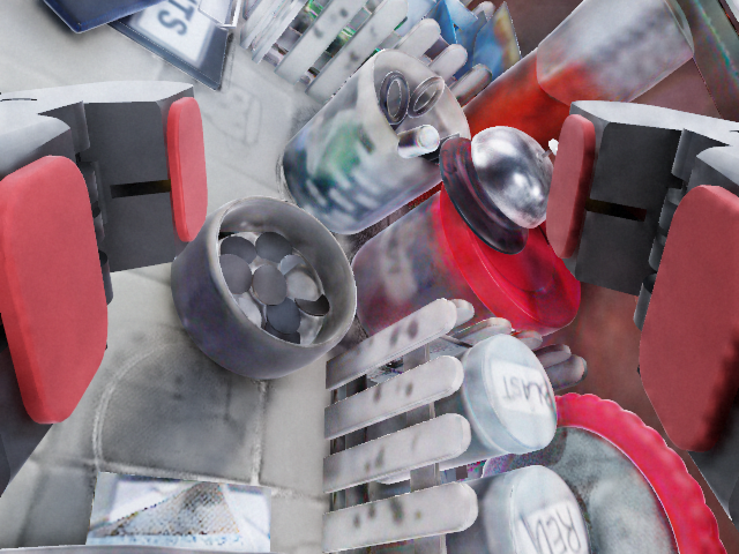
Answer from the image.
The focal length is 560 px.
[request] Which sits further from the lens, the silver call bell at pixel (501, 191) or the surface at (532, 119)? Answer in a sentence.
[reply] I think the surface at (532, 119).
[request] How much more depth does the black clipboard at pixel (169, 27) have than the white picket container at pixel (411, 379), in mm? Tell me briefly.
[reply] Close to 89 millimeters.
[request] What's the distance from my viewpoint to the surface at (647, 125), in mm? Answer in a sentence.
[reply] I'd estimate 119 millimeters.
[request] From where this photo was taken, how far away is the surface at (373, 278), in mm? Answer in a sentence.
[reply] The surface at (373, 278) sits about 368 millimeters away.
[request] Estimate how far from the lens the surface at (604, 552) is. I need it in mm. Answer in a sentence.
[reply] It's roughly 262 millimeters from the lens.
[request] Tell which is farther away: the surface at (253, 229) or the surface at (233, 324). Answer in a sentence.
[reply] I think the surface at (253, 229).
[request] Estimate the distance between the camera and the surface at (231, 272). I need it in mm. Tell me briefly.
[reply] Looks like 305 millimeters.
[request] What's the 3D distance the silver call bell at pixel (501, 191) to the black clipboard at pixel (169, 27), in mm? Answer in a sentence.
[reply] They're about 245 millimeters apart.
